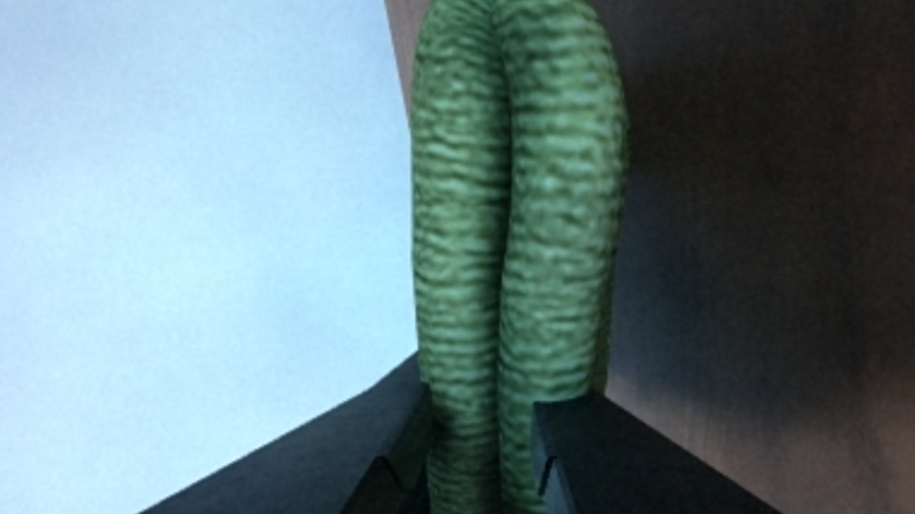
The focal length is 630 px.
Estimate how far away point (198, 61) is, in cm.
32.6
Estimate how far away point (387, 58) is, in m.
0.367
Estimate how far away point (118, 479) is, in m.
0.401
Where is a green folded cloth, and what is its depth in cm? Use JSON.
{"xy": [515, 126], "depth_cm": 7.6}
